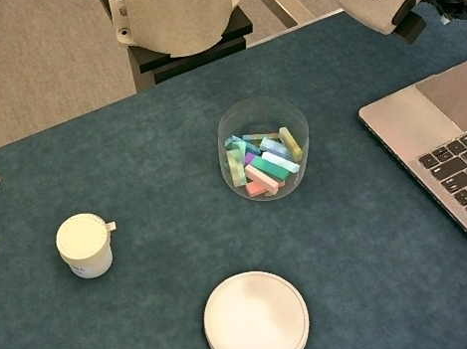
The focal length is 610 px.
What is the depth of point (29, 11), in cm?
214.4
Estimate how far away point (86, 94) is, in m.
1.866
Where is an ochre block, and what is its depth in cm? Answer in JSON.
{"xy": [284, 130], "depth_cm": 70.7}
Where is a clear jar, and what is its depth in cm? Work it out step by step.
Pixel: (273, 116)
Edges: (263, 96), (263, 200)
Span in pixels = 200 − 96 = 104 px
Actual span ≈ 11.7 cm
Depth = focal length × actual span ÷ span in pixels = 610 × 11.7 ÷ 104 = 68.6 cm
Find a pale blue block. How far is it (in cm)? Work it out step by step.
Pixel: (271, 145)
Edges: (261, 142), (289, 153)
Span in pixels = √((289 − 261)² + (153 − 142)²) = 30 px
Actual span ≈ 3.5 cm
Depth = focal length × actual span ÷ span in pixels = 610 × 3.5 ÷ 30 = 71.2 cm
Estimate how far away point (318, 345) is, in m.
0.586
